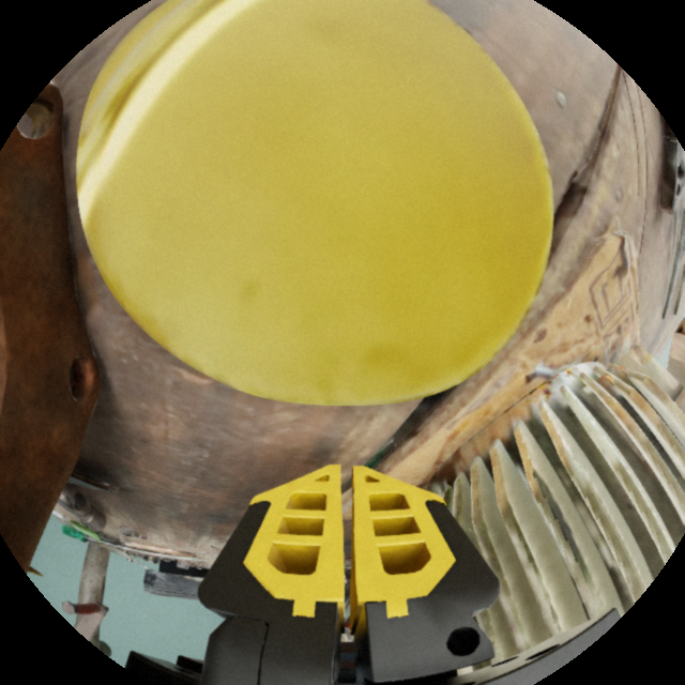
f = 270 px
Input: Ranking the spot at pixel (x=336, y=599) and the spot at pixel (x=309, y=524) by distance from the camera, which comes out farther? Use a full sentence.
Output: Comparing the spot at pixel (x=336, y=599) with the spot at pixel (x=309, y=524), the object at greater depth is the spot at pixel (x=309, y=524).
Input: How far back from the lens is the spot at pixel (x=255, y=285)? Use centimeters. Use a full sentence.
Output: Measured from the camera, the spot at pixel (x=255, y=285) is 8.0 cm away.
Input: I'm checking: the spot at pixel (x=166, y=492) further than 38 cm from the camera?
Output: No.
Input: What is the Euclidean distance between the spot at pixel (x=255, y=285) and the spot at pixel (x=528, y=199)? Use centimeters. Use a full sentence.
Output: In the real scene, the spot at pixel (x=255, y=285) and the spot at pixel (x=528, y=199) are separated by 9.9 cm, point to point.
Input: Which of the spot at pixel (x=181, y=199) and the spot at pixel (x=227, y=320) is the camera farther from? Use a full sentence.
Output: Of the spot at pixel (x=181, y=199) and the spot at pixel (x=227, y=320), the camera is farther from the spot at pixel (x=227, y=320).
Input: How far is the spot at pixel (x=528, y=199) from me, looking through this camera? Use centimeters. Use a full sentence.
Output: The distance between the lens and the spot at pixel (x=528, y=199) is 7.0 cm.
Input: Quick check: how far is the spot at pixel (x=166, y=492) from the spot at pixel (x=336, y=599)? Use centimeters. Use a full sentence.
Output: distance from the spot at pixel (x=166, y=492) to the spot at pixel (x=336, y=599) is roughly 19.8 cm
